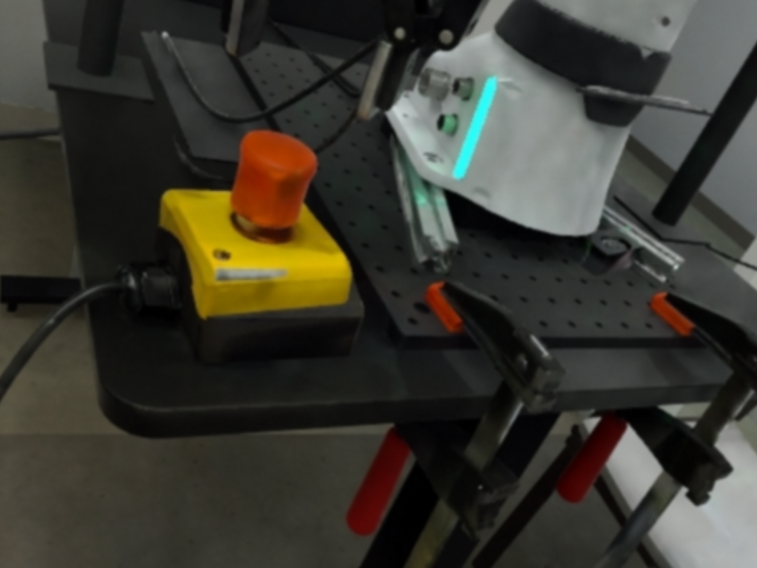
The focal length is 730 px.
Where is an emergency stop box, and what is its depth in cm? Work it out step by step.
Position in the image: (250, 288)
Edge pixels: (114, 276), (351, 276)
Span in the image = 351 - 114 = 237 px
Real span ≈ 11.4 cm
Depth = focal length × real span / span in the image = 730 × 11.4 / 237 = 35.1 cm
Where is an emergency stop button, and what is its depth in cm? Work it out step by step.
Position in the image: (277, 177)
Edge pixels: (256, 224), (285, 135)
Span in the image = √((285 - 256)² + (224 - 135)²) = 94 px
Real span ≈ 4.6 cm
Depth = focal length × real span / span in the image = 730 × 4.6 / 94 = 35.7 cm
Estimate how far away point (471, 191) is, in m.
0.532
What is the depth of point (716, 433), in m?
0.518
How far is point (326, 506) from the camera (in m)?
1.350
